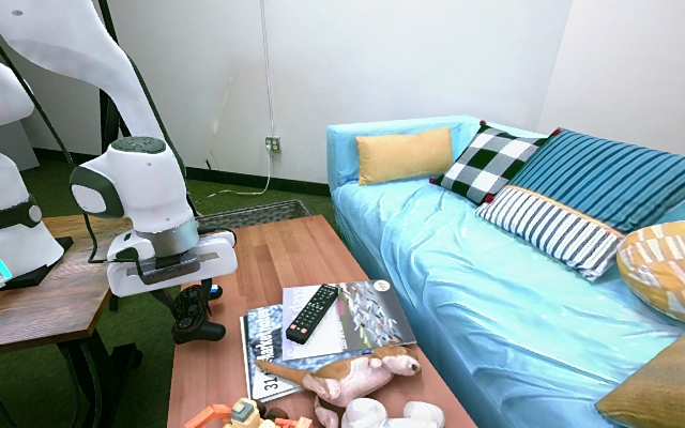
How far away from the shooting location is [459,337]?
731 mm

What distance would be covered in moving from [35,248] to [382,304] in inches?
28.96

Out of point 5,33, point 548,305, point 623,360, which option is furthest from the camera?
point 548,305

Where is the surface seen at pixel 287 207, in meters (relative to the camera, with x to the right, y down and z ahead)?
(-0.271, -0.034, 1.550)

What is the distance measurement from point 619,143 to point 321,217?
3.216 feet

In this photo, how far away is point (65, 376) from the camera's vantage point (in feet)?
3.492

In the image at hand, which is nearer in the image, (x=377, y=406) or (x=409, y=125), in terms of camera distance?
(x=377, y=406)

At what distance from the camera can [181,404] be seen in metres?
0.516

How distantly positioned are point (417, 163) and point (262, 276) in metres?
0.969

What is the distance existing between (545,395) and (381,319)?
0.316 metres

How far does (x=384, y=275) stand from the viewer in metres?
1.157

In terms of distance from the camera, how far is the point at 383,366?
0.531 metres

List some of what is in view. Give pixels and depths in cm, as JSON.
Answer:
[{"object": "plain yellow pillow", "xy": [430, 144], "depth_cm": 151.2}, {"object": "black gamepad", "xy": [195, 326], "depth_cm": 57.5}, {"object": "black remote control", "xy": [307, 322], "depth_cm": 63.1}, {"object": "blue striped pillow", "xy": [591, 207], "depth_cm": 88.9}]

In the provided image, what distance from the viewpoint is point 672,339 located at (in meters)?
0.678

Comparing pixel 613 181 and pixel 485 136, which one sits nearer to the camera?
pixel 613 181

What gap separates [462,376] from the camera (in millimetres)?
804

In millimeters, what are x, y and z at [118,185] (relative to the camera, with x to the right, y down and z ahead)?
(-326, -41, 459)

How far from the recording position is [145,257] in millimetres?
497
